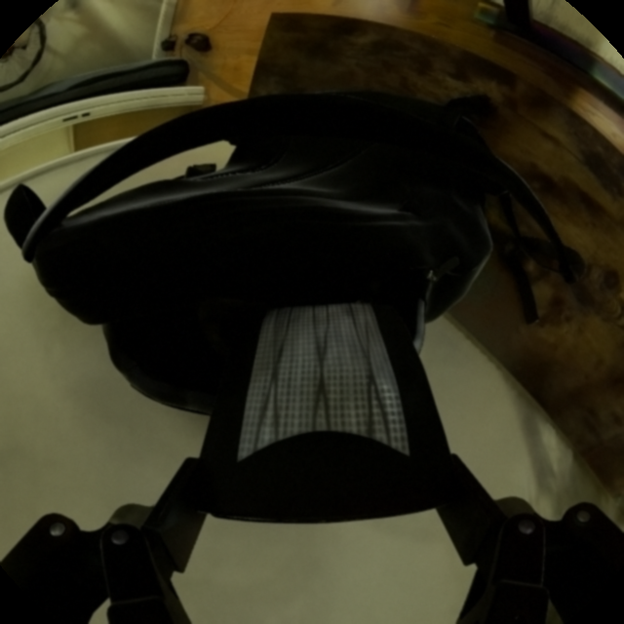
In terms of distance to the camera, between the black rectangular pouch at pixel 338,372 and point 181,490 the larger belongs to the black rectangular pouch at pixel 338,372.
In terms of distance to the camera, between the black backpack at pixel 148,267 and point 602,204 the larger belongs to point 602,204.
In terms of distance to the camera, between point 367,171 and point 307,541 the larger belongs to point 367,171.
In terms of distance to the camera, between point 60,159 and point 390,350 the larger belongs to point 60,159.
